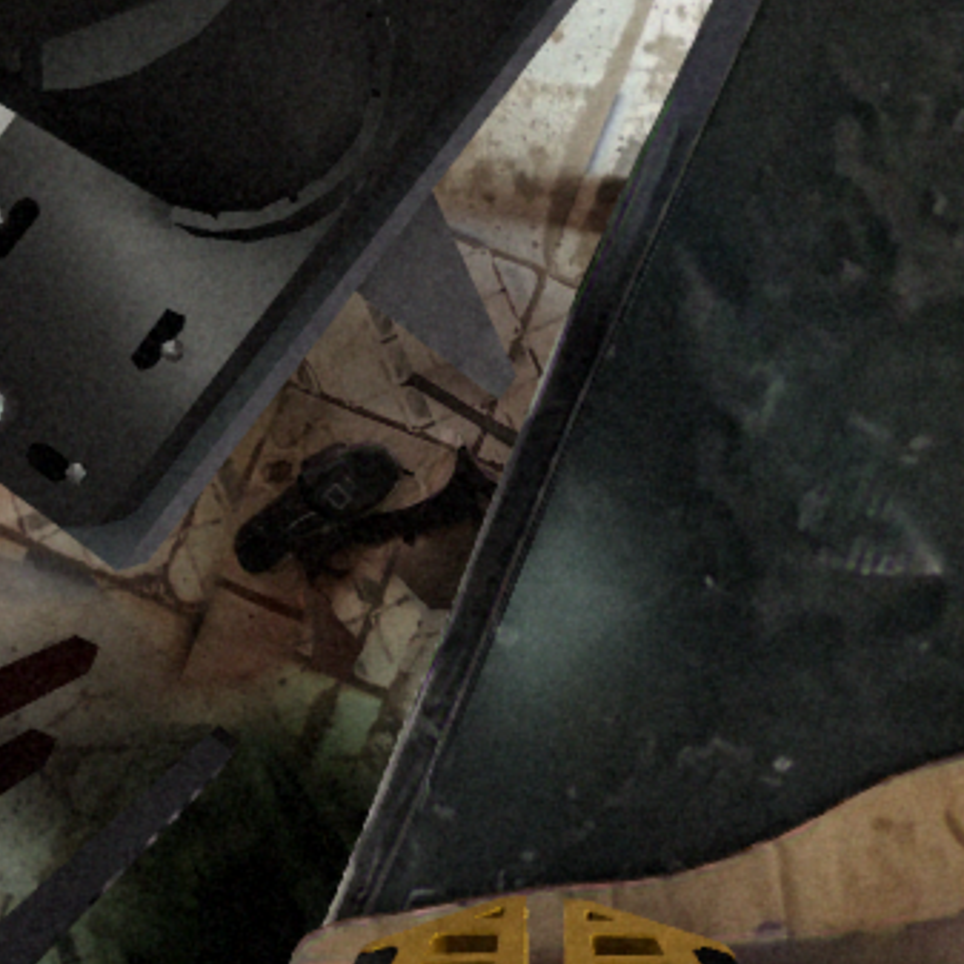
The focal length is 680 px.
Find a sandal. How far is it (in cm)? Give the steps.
Pixel: (341, 487)
Edges: (237, 551), (394, 457)
Span in pixels = sqrt((394 - 237)^2 + (551 - 457)^2) = 183 px
True span ≈ 25.3 cm
Distance = focal length * true span / span in pixels = 680 * 25.3 / 183 = 94.0 cm
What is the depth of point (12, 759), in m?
0.884
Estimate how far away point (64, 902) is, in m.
0.615
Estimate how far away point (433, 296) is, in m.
0.310
